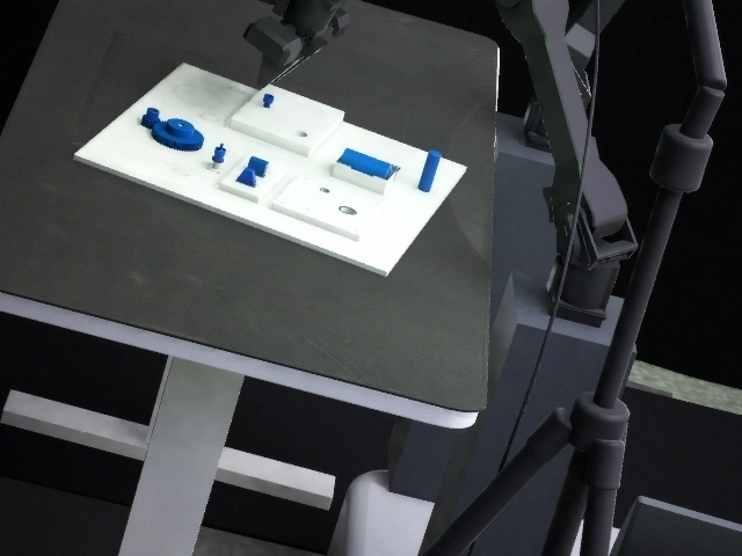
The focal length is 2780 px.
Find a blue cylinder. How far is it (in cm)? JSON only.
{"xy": [426, 182], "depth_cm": 333.6}
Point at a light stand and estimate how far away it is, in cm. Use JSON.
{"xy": [679, 145], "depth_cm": 247.0}
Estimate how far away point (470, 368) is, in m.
2.956
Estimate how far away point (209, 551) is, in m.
3.935
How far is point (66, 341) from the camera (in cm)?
437.1
